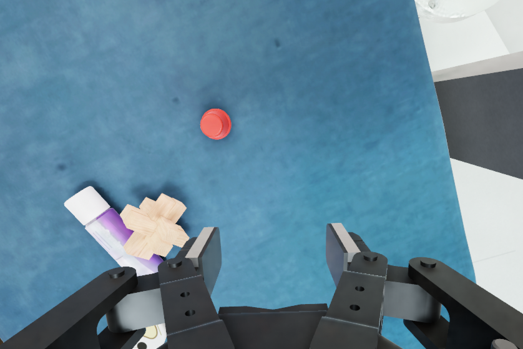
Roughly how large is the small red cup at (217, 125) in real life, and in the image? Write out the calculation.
True span ≈ 3.2 cm
Edges: (205, 113), (227, 135)
Span in pixels = √((227 - 205)² + (135 - 113)²) = 31 px
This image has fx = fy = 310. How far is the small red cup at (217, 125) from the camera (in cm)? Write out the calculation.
Depth = focal length × true span / span in pixels = 310 × 3.2 / 31 = 32.0 cm
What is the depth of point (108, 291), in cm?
9.6
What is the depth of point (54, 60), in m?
0.314
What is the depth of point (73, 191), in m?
0.355
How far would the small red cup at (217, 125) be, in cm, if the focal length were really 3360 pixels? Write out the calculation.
Depth = focal length × true span / span in pixels = 3360 × 3.2 / 31 = 346.8 cm
